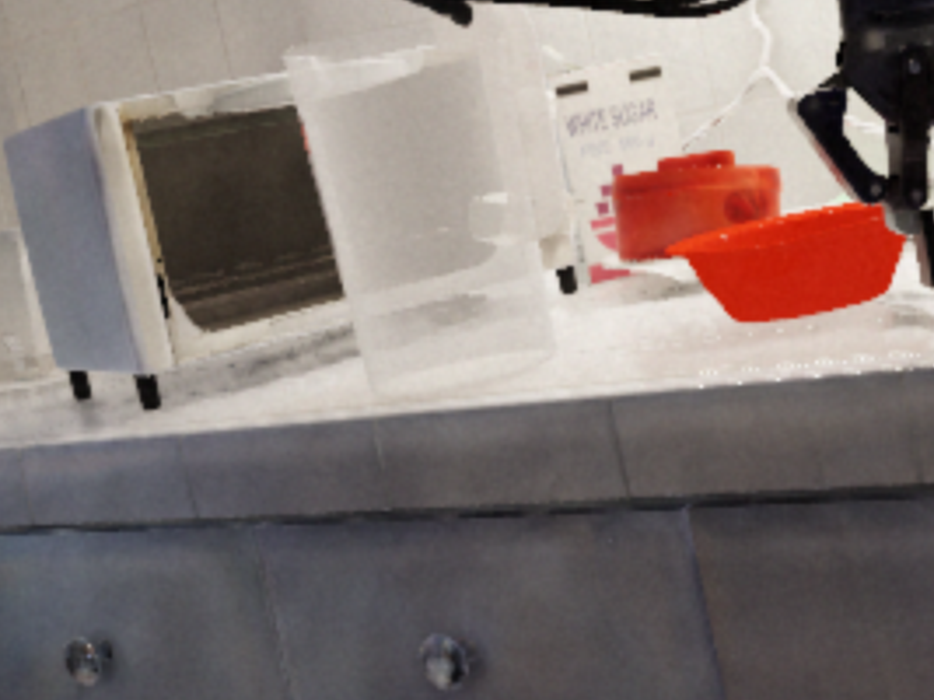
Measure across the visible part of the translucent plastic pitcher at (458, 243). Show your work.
Physical size ≈ 20.4 cm
Edge pixels: (403, 21), (492, 377)
Size in the image = sqrt((492 - 403)^2 + (377 - 21)^2) = 367 px
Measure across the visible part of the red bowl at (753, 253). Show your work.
Physical size ≈ 11.5 cm
Edge pixels: (703, 283), (905, 243)
Size in the image = sqrt((905 - 703)^2 + (283 - 243)^2) = 206 px
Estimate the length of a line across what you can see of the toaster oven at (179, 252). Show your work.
Physical size ≈ 18.1 cm
Edge pixels: (139, 98), (208, 360)
Size in the image = sqrt((208 - 139)^2 + (360 - 98)^2) = 271 px
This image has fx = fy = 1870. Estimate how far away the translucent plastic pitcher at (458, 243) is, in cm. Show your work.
Distance from the camera = focal length * physical size / size in the image = 1870 * 20.4 / 367 = 103.9 cm
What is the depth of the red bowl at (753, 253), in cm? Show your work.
Distance from the camera = focal length * physical size / size in the image = 1870 * 11.5 / 206 = 104.4 cm
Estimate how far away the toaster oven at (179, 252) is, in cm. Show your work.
Distance from the camera = focal length * physical size / size in the image = 1870 * 18.1 / 271 = 124.9 cm
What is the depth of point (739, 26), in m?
1.539
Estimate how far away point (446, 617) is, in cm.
101.5
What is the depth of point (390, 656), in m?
1.048
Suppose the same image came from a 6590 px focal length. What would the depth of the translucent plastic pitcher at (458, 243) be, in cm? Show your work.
Distance from the camera = focal length * physical size / size in the image = 6590 * 20.4 / 367 = 366.3 cm
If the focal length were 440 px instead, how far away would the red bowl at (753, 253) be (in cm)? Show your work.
Distance from the camera = focal length * physical size / size in the image = 440 * 11.5 / 206 = 24.6 cm
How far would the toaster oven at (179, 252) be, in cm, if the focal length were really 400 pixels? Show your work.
Distance from the camera = focal length * physical size / size in the image = 400 * 18.1 / 271 = 26.7 cm
